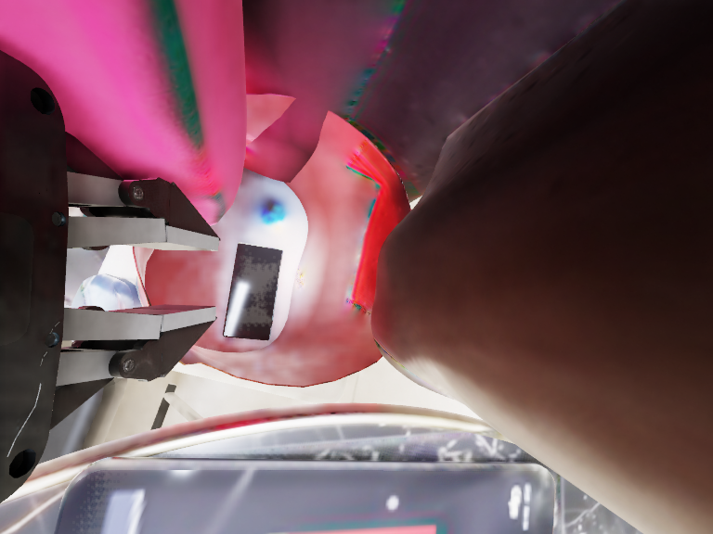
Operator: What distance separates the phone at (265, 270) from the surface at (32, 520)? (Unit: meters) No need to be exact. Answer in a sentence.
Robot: A string stretched from the phone at (265, 270) to the surface at (32, 520) would measure 0.39 metres.
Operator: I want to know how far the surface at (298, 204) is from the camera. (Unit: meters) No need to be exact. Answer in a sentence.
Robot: From the look of it, the surface at (298, 204) is 0.54 metres from the camera.
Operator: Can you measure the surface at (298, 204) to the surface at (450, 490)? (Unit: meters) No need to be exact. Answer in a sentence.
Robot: The straight-line distance between the surface at (298, 204) and the surface at (450, 490) is 0.44 metres.
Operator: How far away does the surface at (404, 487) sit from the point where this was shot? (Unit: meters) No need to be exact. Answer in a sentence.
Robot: From the look of it, the surface at (404, 487) is 0.17 metres from the camera.
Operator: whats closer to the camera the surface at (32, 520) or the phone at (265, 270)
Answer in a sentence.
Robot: Comparing the surface at (32, 520) and the phone at (265, 270), the smaller distance from the camera belongs to the surface at (32, 520).
